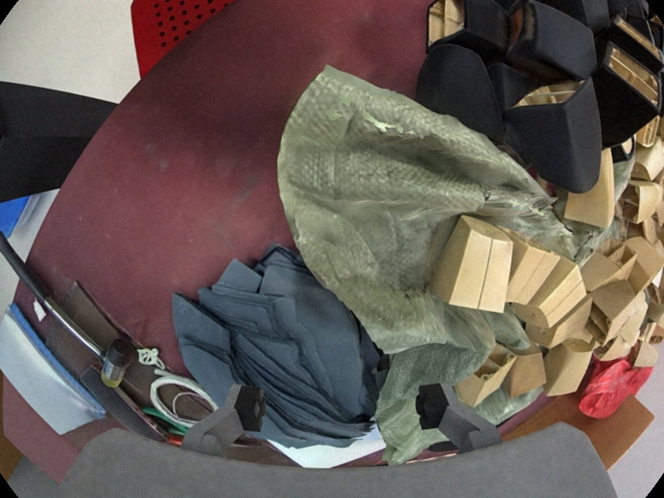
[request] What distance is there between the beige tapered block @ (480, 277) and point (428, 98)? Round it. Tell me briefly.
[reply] Around 14 cm.
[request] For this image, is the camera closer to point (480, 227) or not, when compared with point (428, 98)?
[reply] No
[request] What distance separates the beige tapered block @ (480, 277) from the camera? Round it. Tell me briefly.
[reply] 19 cm or so.
